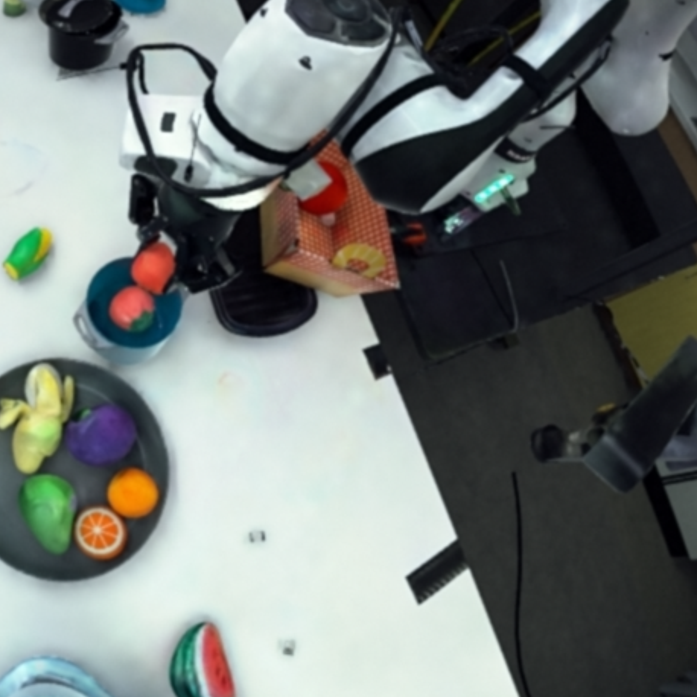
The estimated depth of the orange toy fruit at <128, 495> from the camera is 57.3 centimeters.
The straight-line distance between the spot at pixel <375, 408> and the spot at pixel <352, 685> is 39.8 centimeters.
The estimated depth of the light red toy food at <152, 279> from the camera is 54.3 centimeters.
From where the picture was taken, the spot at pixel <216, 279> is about 49.5 centimeters away.
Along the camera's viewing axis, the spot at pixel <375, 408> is 82.3 centimeters out.
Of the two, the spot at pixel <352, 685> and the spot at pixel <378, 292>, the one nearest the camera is the spot at pixel <352, 685>.
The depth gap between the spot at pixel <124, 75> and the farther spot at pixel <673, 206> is 53.8 centimeters.
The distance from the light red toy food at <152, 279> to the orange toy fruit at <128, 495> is 23.5 centimeters.
